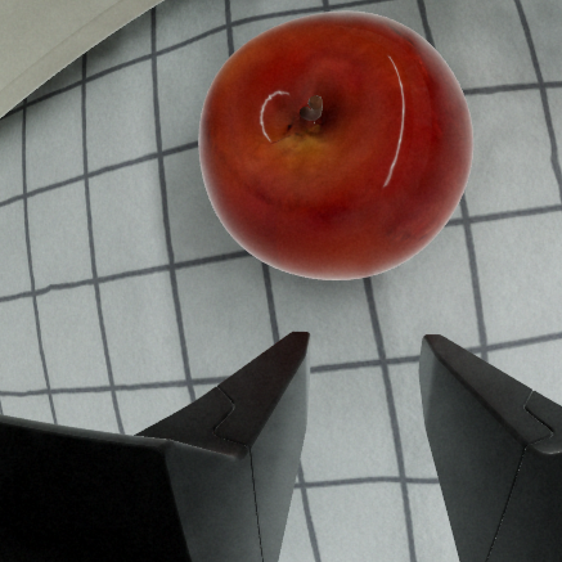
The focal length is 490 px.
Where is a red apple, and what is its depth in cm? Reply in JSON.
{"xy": [353, 121], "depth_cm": 10.9}
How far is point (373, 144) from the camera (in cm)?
10.6
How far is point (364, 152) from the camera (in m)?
0.106
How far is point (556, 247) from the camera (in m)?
0.170
